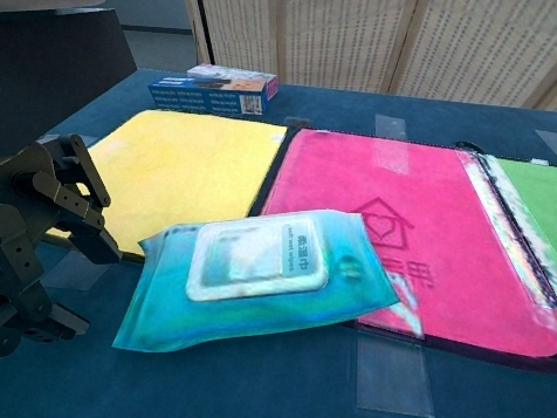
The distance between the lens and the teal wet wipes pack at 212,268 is 17 centimetres.
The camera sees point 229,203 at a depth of 28 centimetres.
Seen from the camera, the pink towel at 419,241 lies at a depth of 23 centimetres.
